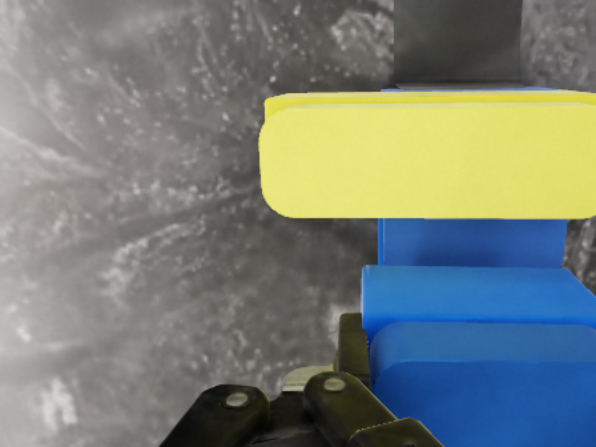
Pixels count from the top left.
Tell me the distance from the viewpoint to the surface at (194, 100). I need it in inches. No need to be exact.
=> Depth: 10 inches.
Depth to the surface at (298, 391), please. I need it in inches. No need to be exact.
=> Close to 5 inches.
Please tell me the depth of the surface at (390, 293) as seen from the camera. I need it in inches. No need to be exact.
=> The surface at (390, 293) sits about 6 inches away.
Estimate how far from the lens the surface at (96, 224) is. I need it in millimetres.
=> The camera is 272 millimetres from the surface at (96, 224).
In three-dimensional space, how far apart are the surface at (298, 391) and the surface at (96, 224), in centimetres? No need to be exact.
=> Estimated: 18 centimetres.
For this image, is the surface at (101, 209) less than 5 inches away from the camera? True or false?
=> False
